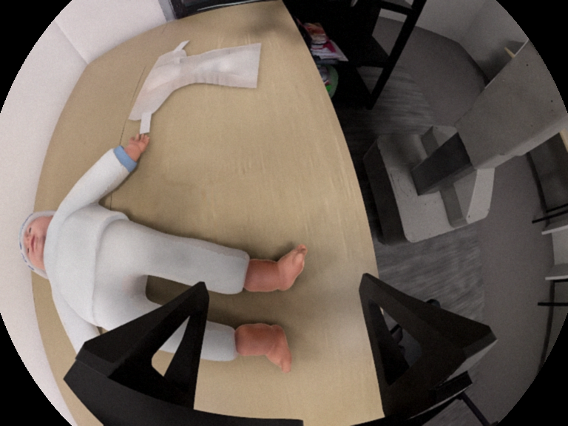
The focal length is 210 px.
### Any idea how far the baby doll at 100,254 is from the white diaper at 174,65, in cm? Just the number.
42.3

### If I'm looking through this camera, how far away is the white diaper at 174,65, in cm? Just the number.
34.3

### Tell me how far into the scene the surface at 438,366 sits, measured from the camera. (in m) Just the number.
0.039

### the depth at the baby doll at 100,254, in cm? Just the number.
17.3

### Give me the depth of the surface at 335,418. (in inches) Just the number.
7.8

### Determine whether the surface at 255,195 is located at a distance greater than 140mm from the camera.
Yes

